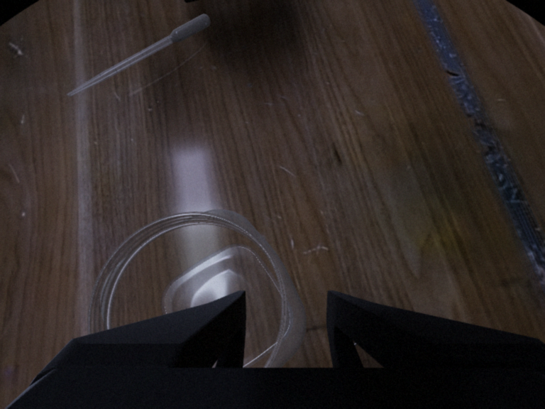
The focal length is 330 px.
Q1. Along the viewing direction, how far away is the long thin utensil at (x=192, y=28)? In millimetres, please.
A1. ~324 millimetres

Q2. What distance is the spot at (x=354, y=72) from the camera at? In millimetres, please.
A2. ~321 millimetres

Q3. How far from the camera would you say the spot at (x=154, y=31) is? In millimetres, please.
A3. ~335 millimetres

